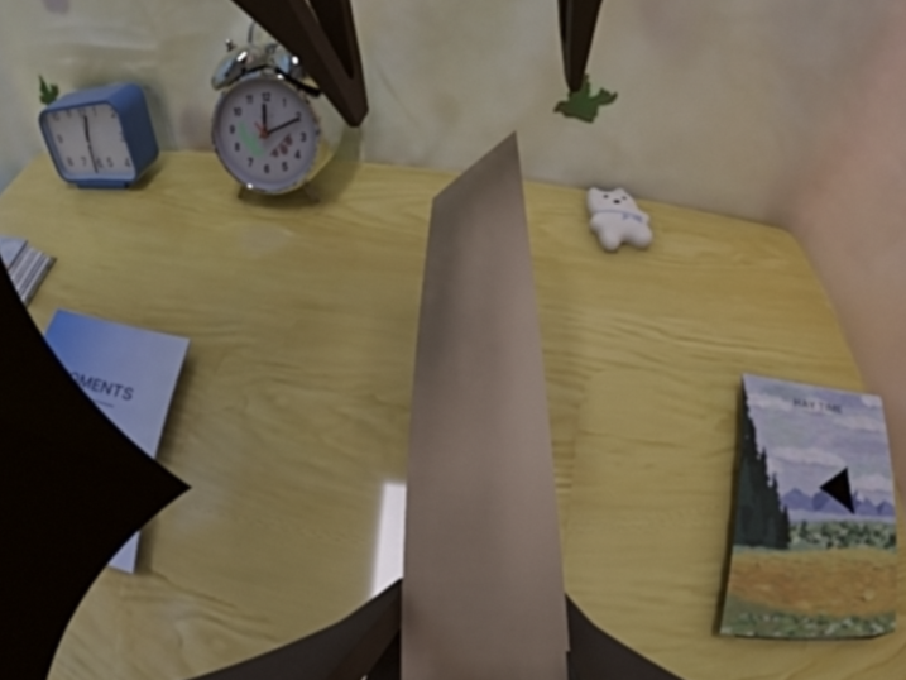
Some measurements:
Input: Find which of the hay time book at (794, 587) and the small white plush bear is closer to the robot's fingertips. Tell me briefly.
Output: The hay time book is closer.
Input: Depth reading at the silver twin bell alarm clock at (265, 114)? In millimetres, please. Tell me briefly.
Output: Roughly 306mm from the viewpoint.
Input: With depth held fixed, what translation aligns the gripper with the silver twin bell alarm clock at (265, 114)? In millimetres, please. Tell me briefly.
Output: I'd say 179mm left and 201mm up.
